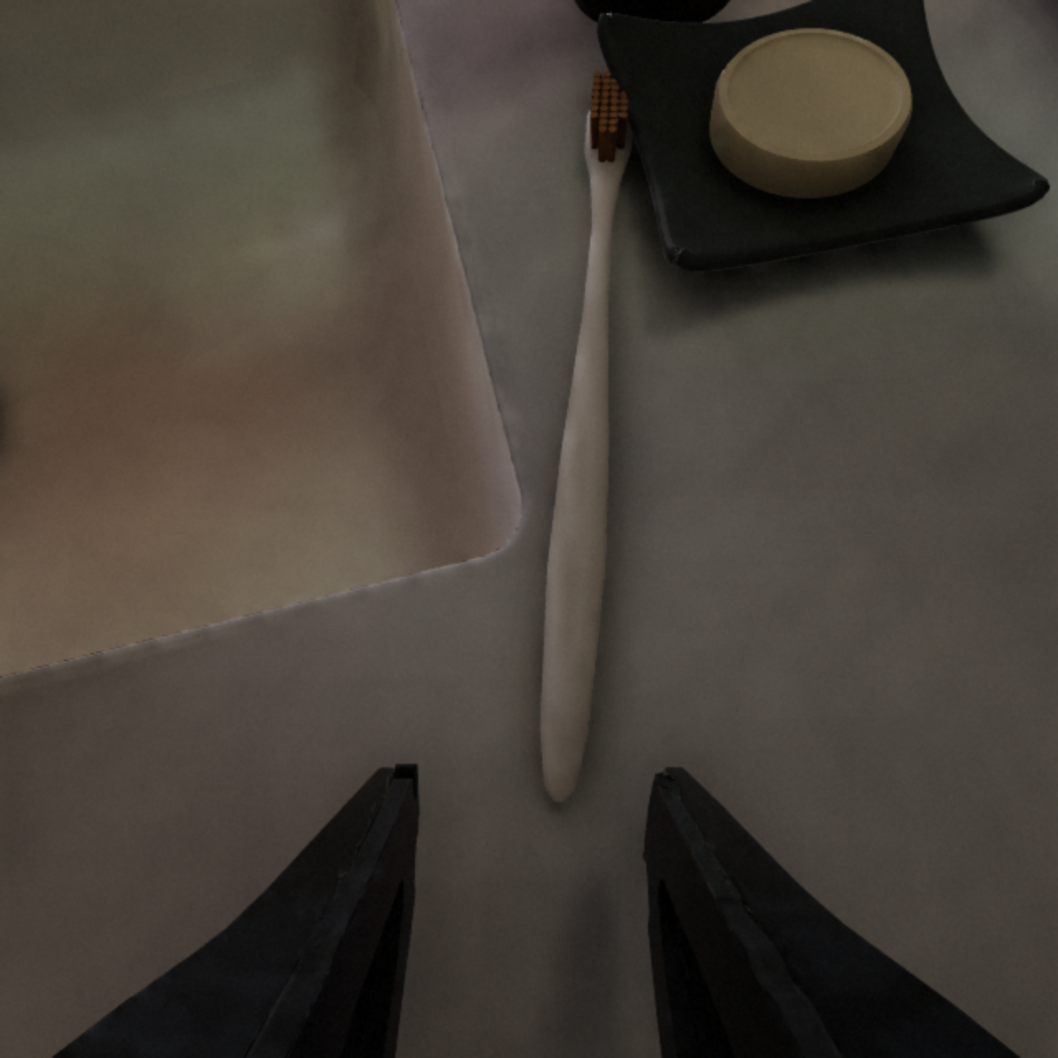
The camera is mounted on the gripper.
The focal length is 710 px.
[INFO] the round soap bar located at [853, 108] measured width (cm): 4.3
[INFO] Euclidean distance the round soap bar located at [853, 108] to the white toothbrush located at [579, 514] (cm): 11.4
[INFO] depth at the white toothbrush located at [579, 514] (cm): 14.7
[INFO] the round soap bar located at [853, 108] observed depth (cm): 16.2
